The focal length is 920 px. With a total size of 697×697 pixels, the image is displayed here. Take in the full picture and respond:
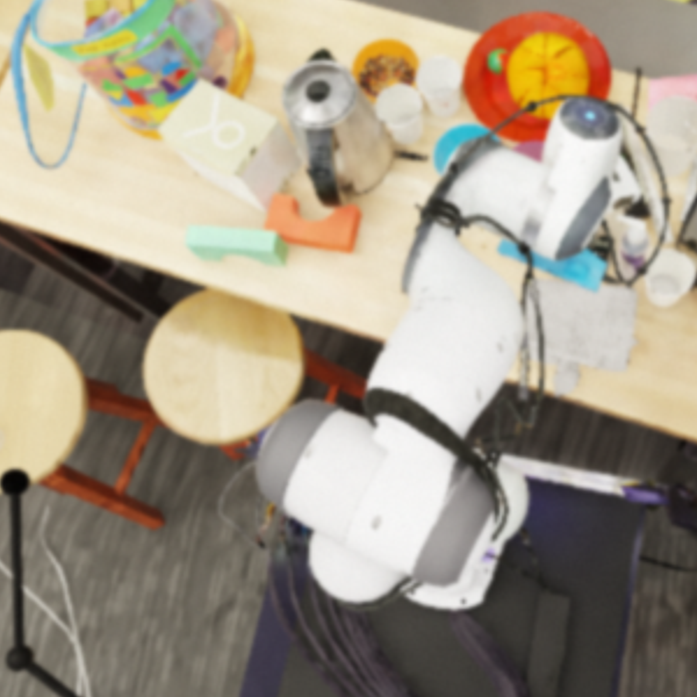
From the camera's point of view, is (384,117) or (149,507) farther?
(149,507)

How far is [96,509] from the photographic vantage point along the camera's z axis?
2.60m

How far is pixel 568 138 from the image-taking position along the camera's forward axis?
38.08 inches

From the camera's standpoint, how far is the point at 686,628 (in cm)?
220.8

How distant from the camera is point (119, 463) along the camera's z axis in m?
2.62

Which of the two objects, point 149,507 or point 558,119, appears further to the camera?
point 149,507

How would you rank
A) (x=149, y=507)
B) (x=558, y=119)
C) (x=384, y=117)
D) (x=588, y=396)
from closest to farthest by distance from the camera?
1. (x=558, y=119)
2. (x=588, y=396)
3. (x=384, y=117)
4. (x=149, y=507)

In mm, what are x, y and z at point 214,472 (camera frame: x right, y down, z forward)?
(-346, 332, 2561)

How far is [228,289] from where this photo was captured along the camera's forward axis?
5.326 ft

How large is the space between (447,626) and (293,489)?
0.73 metres

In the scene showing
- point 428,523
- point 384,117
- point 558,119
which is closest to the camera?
point 428,523

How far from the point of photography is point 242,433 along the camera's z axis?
1882 millimetres

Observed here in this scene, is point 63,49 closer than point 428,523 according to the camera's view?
No

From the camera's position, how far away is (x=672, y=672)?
2.19 meters

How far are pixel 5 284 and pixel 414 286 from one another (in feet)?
7.26

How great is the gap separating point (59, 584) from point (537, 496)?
61.95 inches

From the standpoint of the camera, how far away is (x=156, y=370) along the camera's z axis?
195.4 cm

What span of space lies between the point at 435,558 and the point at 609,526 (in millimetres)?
739

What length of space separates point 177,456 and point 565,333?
4.656 ft

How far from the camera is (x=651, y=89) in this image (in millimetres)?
1534

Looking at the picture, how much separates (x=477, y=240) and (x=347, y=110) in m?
0.31

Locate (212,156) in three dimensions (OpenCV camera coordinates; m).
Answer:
(-0.207, -0.302, 1.493)

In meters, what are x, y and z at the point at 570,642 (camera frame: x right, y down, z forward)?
(0.341, 0.452, 1.385)
